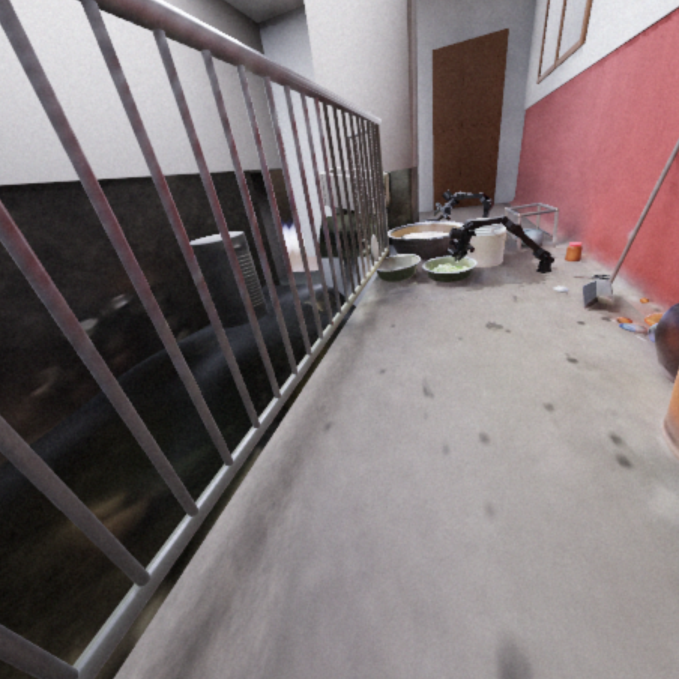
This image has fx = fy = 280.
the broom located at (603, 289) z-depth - 1.147m
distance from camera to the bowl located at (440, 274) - 1.645m
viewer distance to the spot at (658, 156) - 0.999m
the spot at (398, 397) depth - 0.996m
